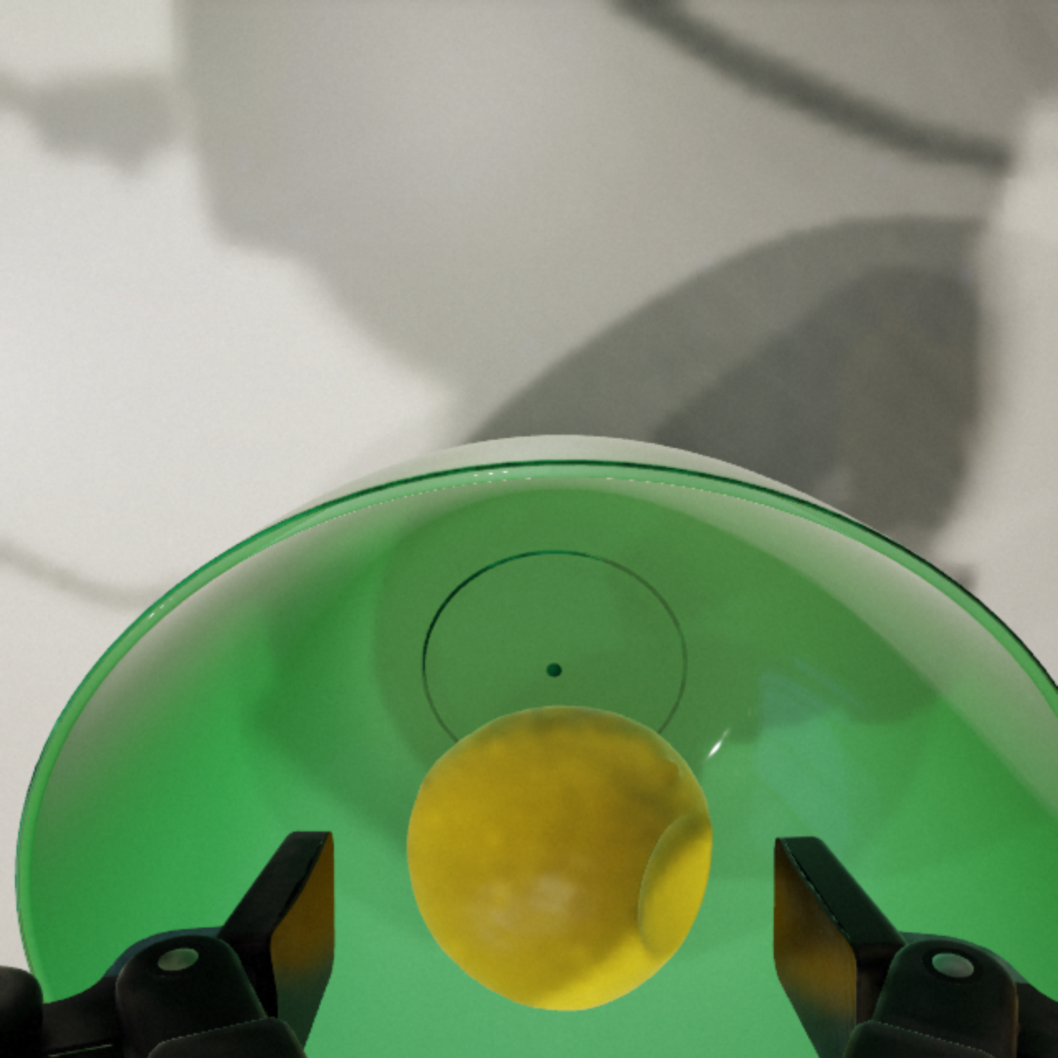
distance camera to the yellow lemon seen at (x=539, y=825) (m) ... 0.169
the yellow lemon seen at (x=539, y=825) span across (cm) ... 6.0
